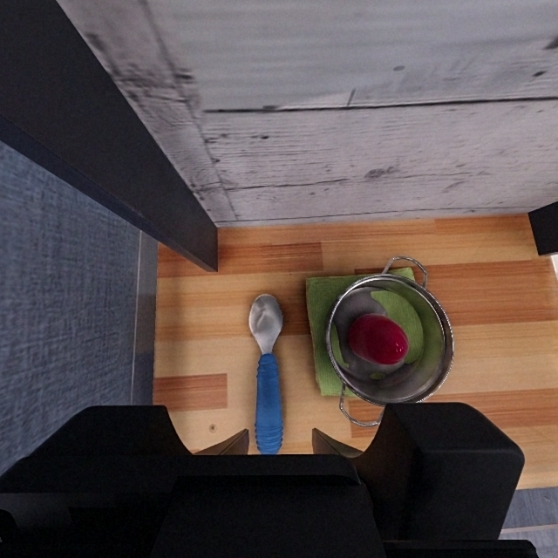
L/R of the spoon located at column 268, row 309 w.r.t. gripper: Left
depth reading for the silver metal pan located at column 418, row 373: 6.5 in
distance from fingertips to the spot at pixel column 209, row 323: 4.2 in
TCP to the spoon located at column 268, row 309 along tool axis: 2.8 in
gripper lateral delta to the spot at pixel column 521, row 397: 8.7 in to the right
gap fingertips the dark red rounded cone located at column 382, row 334: 3.9 in
sideways alignment to the silver metal pan located at column 418, row 373: 4.5 in to the right
the spot at pixel column 521, row 397 depth from viewpoint: 7.2 in
